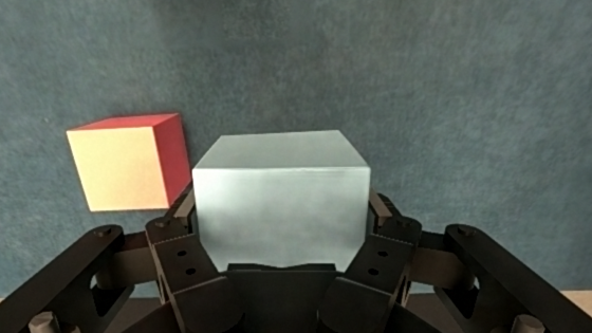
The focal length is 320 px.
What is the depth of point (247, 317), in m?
0.072
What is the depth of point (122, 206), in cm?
27.5
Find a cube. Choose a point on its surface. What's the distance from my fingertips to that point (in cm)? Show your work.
Where the fingertips would meet: pixel (281, 201), depth ≈ 15.7 cm
Cube: pixel (151, 177), depth ≈ 26.4 cm
Ahead = object depth − fingertip depth = 26.4 − 15.7 = 10.7 cm
Right of the fingertips ≈ -10.5 cm
Down from the fingertips ≈ -1.5 cm
Straight-line distance = √(ahead² + right² + down²) = √(10.7² + (-10.5)² + (-1.5)²) = 15.1 cm
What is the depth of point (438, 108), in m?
0.304
